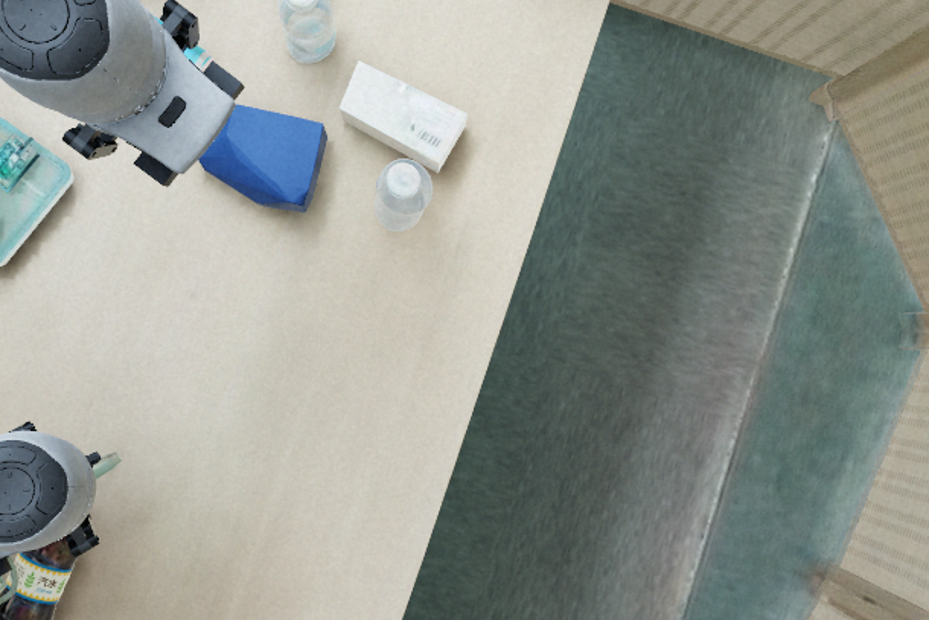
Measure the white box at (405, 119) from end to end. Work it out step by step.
Actual span ≈ 13.3 cm
Endpoints: (345, 89), (455, 144)
Span in pixels = √((455 − 345)² + (144 − 89)²) = 123 px
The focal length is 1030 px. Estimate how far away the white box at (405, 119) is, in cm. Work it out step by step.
Depth = focal length × actual span ÷ span in pixels = 1030 × 13.3 ÷ 123 = 111.4 cm
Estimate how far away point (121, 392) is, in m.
1.134
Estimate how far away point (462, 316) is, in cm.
115.5
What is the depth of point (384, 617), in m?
1.122
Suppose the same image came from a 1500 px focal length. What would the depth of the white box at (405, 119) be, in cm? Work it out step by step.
Depth = focal length × actual span ÷ span in pixels = 1500 × 13.3 ÷ 123 = 162.2 cm
